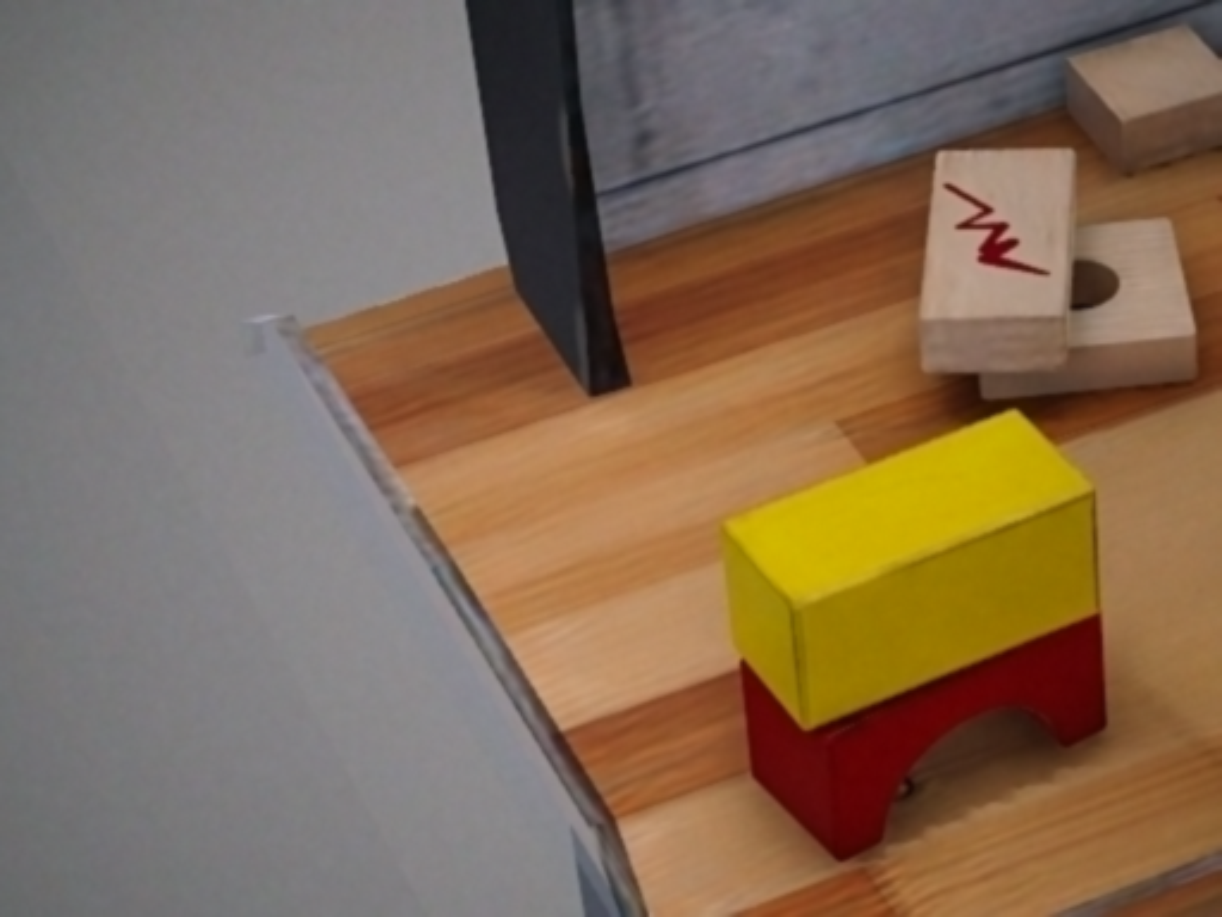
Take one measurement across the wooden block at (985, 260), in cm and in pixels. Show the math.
True size ≈ 3.0 cm
Endpoints: (924, 260), (1073, 260)
Apparent size = 1073 - 924 = 149 px
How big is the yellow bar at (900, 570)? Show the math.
True size ≈ 6.9 cm
Endpoints: (732, 638), (1095, 493)
Apparent size = √((1095 - 732)² + (638 - 493)²) = 391 px
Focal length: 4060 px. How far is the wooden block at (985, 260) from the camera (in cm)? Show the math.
Distance from the camera = focal length · true size / apparent size = 4060 · 3.0 / 149 = 81.7 cm
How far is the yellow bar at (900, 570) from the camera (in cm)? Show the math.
Distance from the camera = focal length · true size / apparent size = 4060 · 6.9 / 391 = 71.6 cm
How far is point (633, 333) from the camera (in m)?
0.858
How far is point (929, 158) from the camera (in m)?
0.898
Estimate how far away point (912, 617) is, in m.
0.701
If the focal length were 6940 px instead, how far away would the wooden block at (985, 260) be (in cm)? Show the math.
Distance from the camera = focal length · true size / apparent size = 6940 · 3.0 / 149 = 139.7 cm
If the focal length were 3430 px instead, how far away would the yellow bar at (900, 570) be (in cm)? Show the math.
Distance from the camera = focal length · true size / apparent size = 3430 · 6.9 / 391 = 60.5 cm
